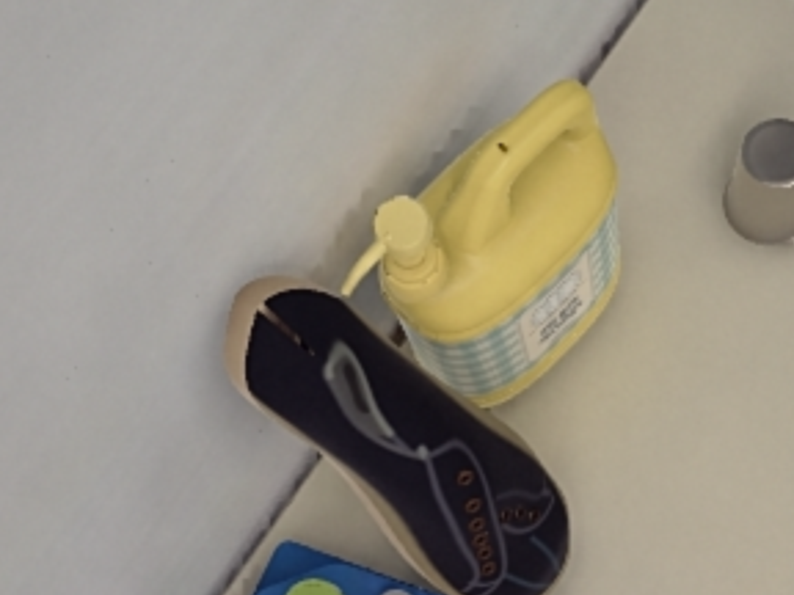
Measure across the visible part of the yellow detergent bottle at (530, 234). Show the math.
Actual size ≈ 16.1 cm
Opposite edges: (413, 352), (611, 154)
Size in the image = √((611 − 413)² + (352 − 154)²) = 280 px
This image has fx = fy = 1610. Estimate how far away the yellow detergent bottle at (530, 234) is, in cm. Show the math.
Distance = focal length × actual size / size in the image = 1610 × 16.1 / 280 = 92.6 cm
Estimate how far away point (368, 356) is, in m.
0.780
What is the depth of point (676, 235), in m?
1.041
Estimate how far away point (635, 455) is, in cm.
100.1
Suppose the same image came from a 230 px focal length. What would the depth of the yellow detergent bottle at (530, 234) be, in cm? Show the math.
Distance = focal length × actual size / size in the image = 230 × 16.1 / 280 = 13.2 cm
